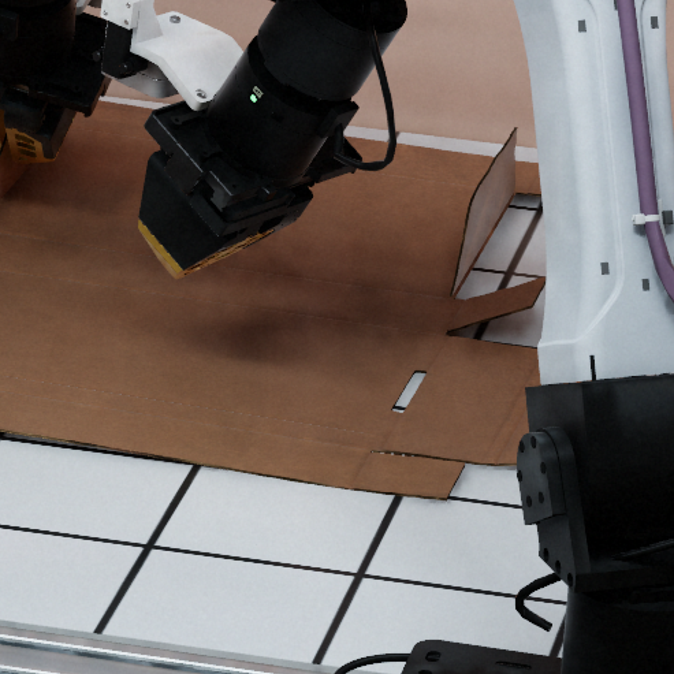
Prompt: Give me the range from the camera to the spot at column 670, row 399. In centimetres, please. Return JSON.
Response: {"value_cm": 213}

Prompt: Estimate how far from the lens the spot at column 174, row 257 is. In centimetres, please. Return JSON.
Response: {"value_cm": 251}

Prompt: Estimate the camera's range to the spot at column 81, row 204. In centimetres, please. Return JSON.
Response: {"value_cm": 275}

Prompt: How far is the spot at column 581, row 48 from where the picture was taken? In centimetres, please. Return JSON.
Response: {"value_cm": 213}

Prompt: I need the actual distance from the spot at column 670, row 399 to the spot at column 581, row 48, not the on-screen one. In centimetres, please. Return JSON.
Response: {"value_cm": 15}

